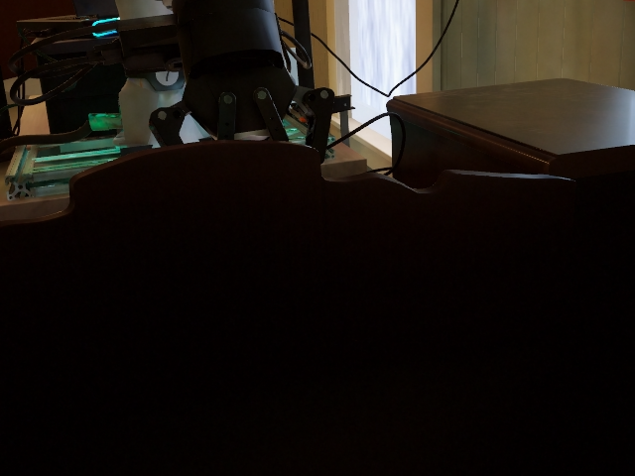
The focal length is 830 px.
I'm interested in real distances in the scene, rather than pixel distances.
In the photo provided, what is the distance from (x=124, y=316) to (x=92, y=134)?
3.438ft

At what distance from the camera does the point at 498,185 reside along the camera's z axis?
24.02 inches

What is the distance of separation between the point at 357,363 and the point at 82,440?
209 millimetres

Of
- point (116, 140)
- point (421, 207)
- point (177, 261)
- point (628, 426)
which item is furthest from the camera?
point (116, 140)

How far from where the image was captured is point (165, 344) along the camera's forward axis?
582 mm

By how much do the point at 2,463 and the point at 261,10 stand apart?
371mm

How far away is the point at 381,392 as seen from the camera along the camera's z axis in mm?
650

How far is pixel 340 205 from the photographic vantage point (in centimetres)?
58.1

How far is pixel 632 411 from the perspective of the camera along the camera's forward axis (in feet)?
2.370

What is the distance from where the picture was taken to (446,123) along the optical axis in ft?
2.629

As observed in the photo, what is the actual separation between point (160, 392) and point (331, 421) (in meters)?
0.139

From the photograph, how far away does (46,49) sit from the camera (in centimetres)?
147.2

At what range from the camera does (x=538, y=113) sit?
0.794 m

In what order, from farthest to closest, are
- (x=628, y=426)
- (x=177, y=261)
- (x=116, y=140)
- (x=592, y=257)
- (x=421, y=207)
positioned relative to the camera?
1. (x=116, y=140)
2. (x=628, y=426)
3. (x=592, y=257)
4. (x=421, y=207)
5. (x=177, y=261)

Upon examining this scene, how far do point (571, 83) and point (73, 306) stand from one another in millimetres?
655

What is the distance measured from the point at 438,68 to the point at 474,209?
1.304m

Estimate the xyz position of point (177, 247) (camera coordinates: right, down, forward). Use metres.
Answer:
(-0.095, 0.006, 0.559)

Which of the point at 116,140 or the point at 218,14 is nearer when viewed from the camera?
the point at 218,14

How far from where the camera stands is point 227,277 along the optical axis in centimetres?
57.7

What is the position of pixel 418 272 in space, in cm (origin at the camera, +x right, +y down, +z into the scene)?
(7.5, 2.6, 61.7)

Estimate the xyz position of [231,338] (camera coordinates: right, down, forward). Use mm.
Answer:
(-62, 72, 594)

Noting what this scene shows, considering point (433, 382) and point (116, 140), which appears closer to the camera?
point (433, 382)

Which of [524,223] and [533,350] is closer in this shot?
[524,223]
